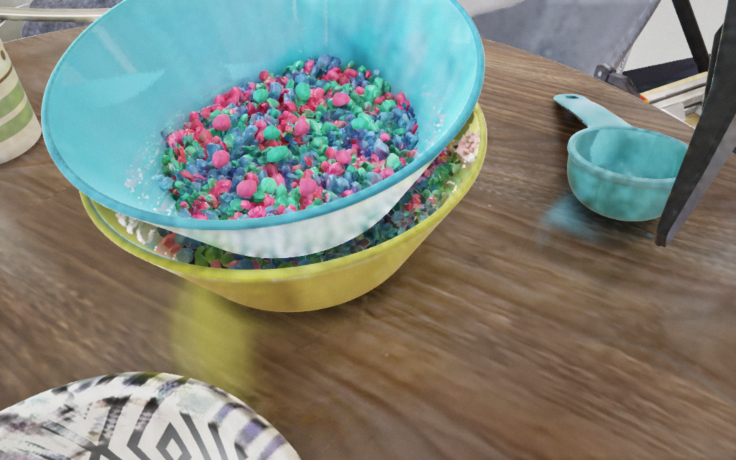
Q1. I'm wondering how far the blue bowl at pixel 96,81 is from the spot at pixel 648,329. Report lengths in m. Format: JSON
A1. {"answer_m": 0.268}

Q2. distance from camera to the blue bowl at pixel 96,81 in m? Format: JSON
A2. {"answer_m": 0.214}

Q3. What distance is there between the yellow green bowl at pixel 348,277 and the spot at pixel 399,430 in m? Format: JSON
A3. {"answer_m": 0.065}

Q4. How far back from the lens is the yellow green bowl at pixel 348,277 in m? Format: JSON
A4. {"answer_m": 0.175}

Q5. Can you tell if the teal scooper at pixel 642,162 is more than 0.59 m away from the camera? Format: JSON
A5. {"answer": false}

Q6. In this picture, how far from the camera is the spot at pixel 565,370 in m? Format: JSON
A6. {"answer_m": 0.202}

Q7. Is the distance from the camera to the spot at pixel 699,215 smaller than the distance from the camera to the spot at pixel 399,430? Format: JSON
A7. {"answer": false}

